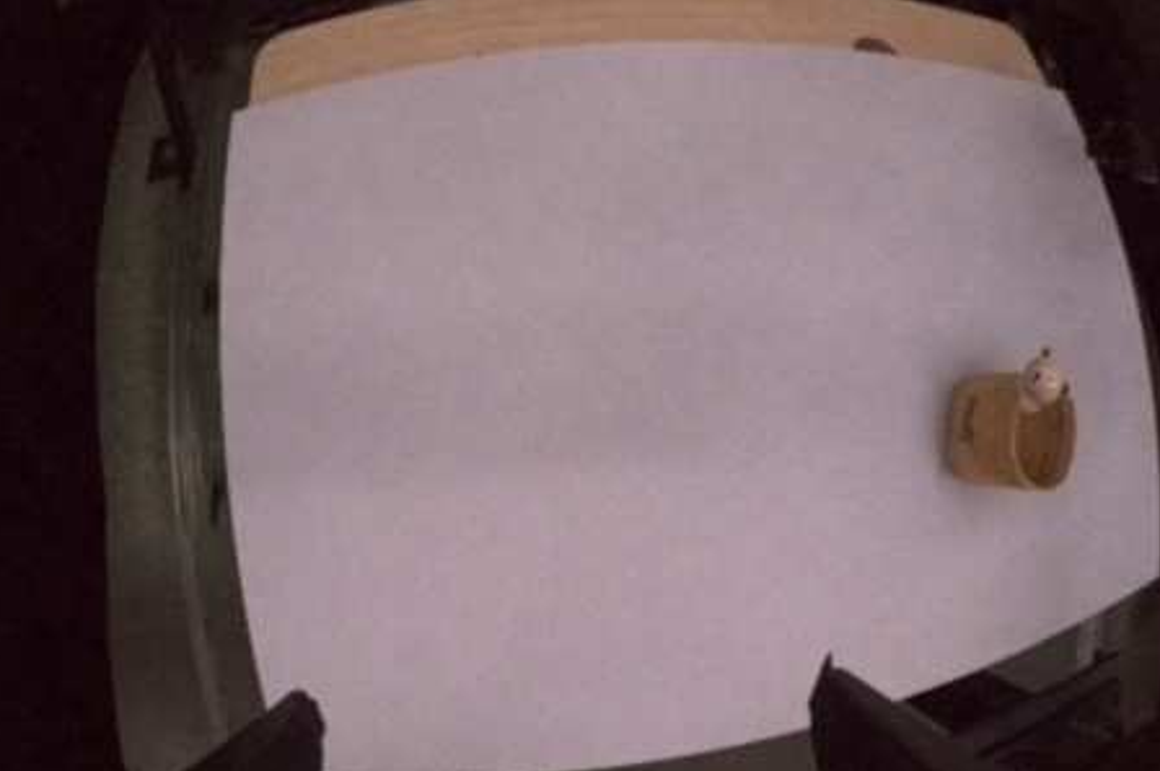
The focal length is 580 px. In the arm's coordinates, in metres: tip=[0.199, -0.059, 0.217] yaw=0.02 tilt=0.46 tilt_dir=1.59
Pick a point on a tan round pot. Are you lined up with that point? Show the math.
Tan round pot: at (1037, 443)
Where the gripper would land: (559, 536)
Error right in the picture ≈ 0.332 m
Error up in the picture ≈ 0.042 m
Picture right, in the arm's axes = (cos(yaw), sin(yaw)) = (cos(0.02), sin(0.02)) = (1.000, 0.020)
Picture up, in the arm's axes = (-sin(yaw), cos(yaw)) = (-0.020, 1.000)
Move = error right × picture right + error up × picture up = 0.332 × (1.000, 0.020) + 0.042 × (-0.020, 1.000) = (0.331, 0.049) m
Goal = tip + move = (0.199, -0.059) + (0.331, 0.049) = (0.530, -0.010) m
Distance to move = √(0.331² + 0.049²) = 0.335 m
Lined up (within 0.02 m)? 0.335 ≥ 0.02, so no
